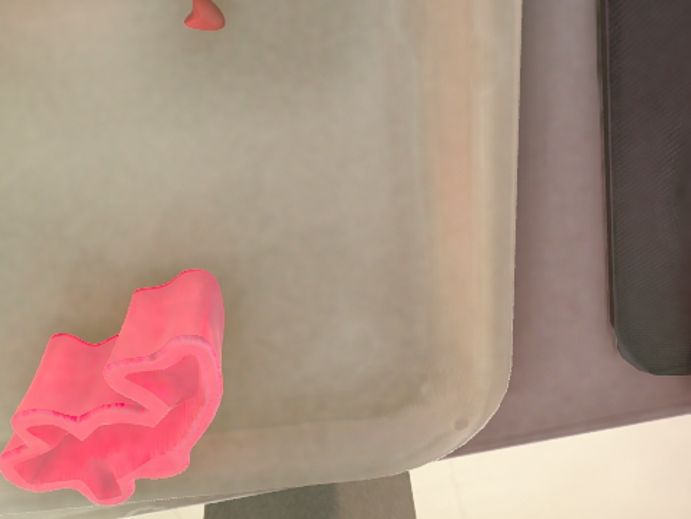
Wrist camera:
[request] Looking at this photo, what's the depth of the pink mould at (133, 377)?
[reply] 0.187 meters
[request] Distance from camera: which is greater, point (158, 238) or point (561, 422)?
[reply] Point (561, 422)
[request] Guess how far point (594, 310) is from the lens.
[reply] 0.224 meters
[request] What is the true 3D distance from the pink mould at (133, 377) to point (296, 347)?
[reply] 0.051 meters
